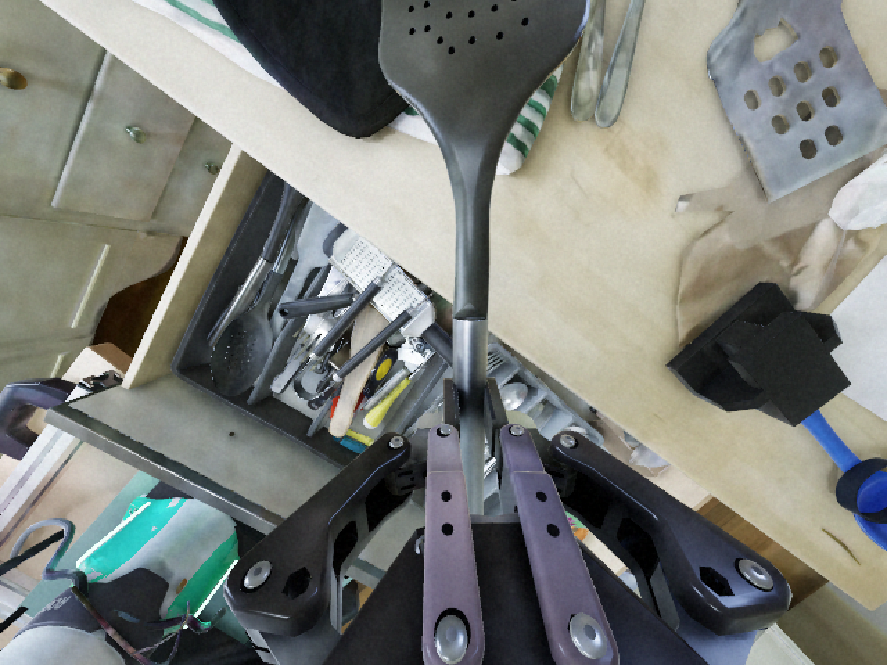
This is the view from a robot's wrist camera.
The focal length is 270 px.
Question: How far is the open drawer seen at (189, 446) in front of your fingers, counting only the direction they point?
Answer: 0.136m

Question: How far is the slotted server seen at (805, 18) in front of your fingers, counting only the direction they point?
Answer: 0.126m

Question: In this wrist-cam shot, is the open drawer seen at (189, 446) on the left or the right side of the fingers?
Answer: left

Question: how far sideways is the slotted server seen at (805, 18) from the tool tip
Answer: right: 0.235m

